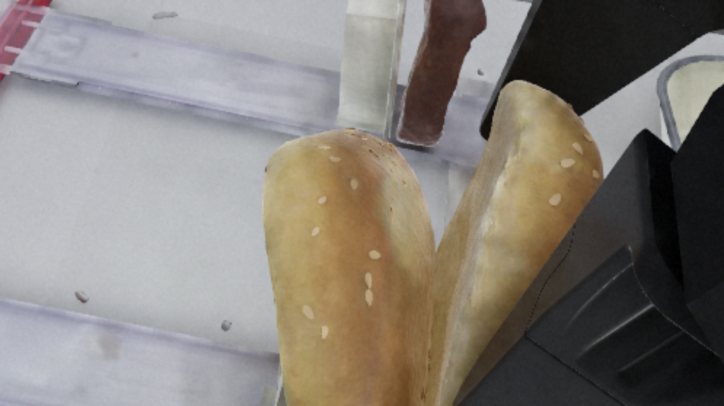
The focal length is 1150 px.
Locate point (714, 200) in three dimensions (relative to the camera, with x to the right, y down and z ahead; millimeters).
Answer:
(41, 0, 134)

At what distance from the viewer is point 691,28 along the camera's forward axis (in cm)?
25.5

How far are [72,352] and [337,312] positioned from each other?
3.84 inches

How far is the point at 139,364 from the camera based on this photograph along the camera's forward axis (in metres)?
0.29

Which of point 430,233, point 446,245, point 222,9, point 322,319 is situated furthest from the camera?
point 222,9

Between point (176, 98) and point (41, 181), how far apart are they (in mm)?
55

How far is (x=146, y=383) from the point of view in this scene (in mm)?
283

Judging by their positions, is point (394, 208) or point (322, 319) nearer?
point (322, 319)

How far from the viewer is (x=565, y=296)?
0.17 metres

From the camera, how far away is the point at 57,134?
14.02 inches

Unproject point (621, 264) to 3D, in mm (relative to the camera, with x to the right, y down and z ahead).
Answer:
(34, 8, 152)

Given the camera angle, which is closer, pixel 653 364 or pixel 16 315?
pixel 653 364

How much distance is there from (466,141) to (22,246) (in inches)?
5.76

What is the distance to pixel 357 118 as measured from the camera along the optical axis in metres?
0.38

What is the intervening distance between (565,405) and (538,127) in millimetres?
56

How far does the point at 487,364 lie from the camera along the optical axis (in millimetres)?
195

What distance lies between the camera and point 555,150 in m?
0.22
